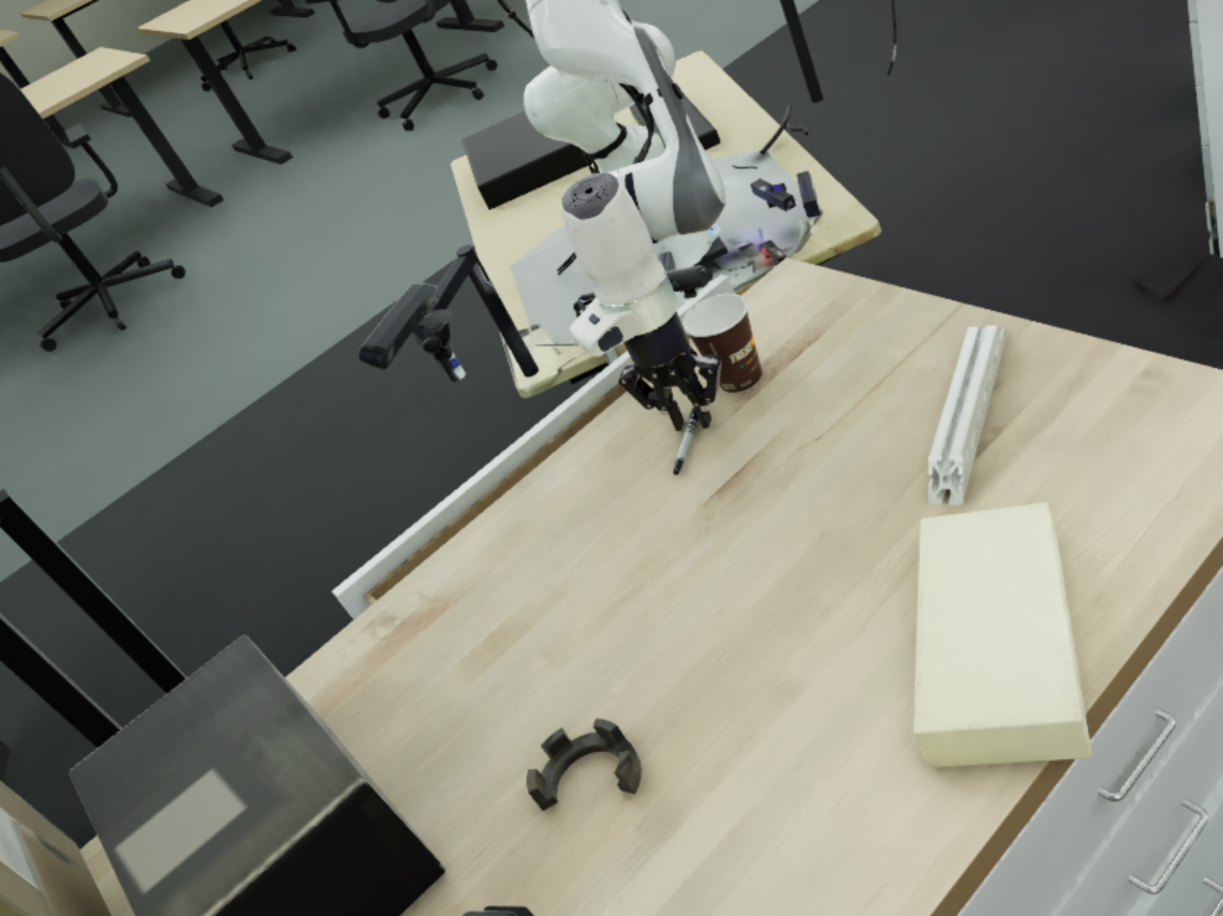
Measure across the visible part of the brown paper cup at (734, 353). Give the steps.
True span ≈ 12.9 cm
Edge pixels: (707, 299), (751, 386)
Apparent span = √((751 - 707)² + (386 - 299)²) = 97 px
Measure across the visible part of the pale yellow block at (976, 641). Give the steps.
True span ≈ 13.7 cm
Edge pixels: (916, 649), (1071, 629)
Apparent span = √((1071 - 916)² + (649 - 629)²) = 156 px
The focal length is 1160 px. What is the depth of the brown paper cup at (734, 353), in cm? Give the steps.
Distance from the camera = focal length · true span / apparent span = 1160 · 12.9 / 97 = 154.3 cm
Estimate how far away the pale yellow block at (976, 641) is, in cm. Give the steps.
Distance from the camera = focal length · true span / apparent span = 1160 · 13.7 / 156 = 101.9 cm
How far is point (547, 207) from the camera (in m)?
2.431
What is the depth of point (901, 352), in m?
1.488
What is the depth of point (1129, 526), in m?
1.148
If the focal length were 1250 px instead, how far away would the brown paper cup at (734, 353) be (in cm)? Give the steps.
Distance from the camera = focal length · true span / apparent span = 1250 · 12.9 / 97 = 166.2 cm
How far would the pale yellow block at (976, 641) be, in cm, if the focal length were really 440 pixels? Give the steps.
Distance from the camera = focal length · true span / apparent span = 440 · 13.7 / 156 = 38.6 cm
